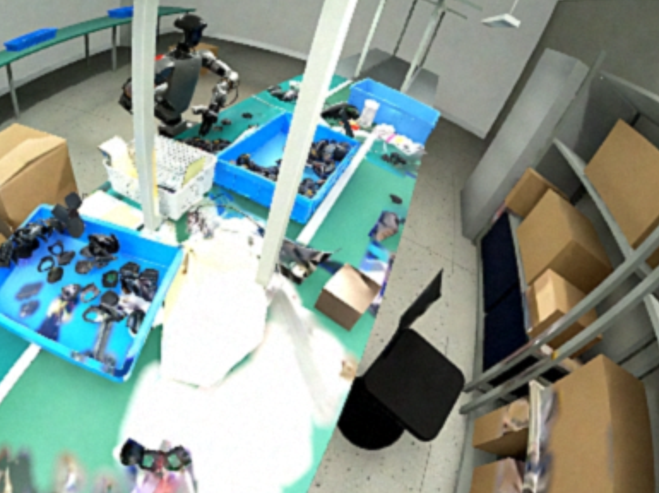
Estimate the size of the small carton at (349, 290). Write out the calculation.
Physical span ≈ 15.8 cm
Edge pixels: (330, 319), (362, 273)
Span in pixels = √((362 - 330)² + (319 - 273)²) = 56 px
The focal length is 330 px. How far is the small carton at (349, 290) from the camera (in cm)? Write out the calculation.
Depth = focal length · physical span / span in pixels = 330 · 15.8 / 56 = 93.1 cm
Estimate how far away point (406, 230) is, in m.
2.51
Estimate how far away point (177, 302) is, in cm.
83.1
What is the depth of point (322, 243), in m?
1.11
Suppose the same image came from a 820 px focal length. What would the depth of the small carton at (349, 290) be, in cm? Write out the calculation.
Depth = focal length · physical span / span in pixels = 820 · 15.8 / 56 = 231.4 cm
